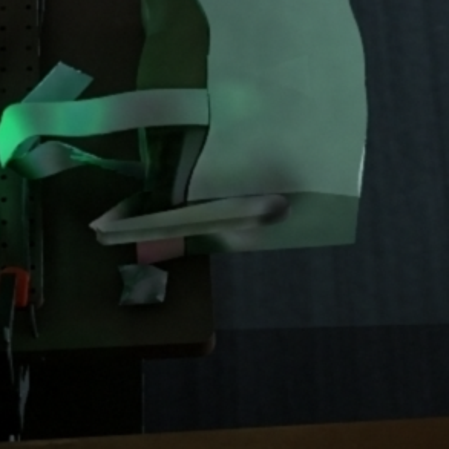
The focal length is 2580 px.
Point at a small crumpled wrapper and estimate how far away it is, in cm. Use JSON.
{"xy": [152, 281], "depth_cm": 232.9}
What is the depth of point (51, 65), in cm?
249.5
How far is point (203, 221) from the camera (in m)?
2.282
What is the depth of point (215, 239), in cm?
234.5
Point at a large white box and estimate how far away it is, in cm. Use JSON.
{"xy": [265, 63], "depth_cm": 236.7}
